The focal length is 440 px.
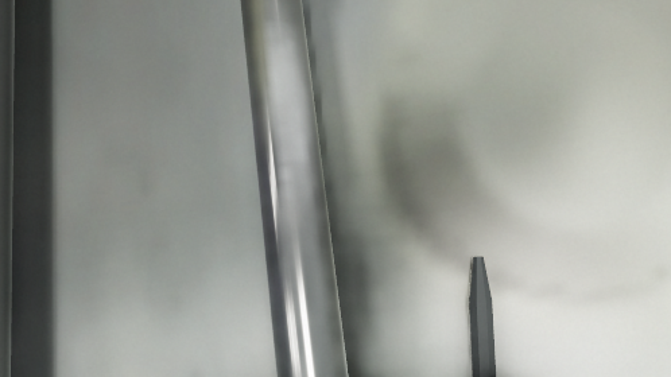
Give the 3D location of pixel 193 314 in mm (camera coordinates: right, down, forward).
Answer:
(-38, 39, 143)

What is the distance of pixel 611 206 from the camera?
115mm

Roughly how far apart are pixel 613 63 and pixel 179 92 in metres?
0.141

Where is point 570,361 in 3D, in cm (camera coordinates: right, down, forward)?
(6.8, 5.0, 10.9)

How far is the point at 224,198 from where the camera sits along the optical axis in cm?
14.9

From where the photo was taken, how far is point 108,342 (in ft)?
0.485

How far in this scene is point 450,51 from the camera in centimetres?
14.1

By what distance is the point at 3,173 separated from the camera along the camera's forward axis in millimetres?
146

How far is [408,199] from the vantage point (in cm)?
13.3

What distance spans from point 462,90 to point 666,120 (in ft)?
0.212

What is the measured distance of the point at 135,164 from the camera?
0.526ft

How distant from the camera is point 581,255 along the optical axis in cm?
11.5

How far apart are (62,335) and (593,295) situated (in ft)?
0.520

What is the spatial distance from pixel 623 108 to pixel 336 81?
0.303 feet

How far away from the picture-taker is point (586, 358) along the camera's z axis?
10.8cm

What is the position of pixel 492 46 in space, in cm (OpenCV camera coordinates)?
(5.3, -4.6, 13.8)

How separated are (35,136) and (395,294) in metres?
0.128
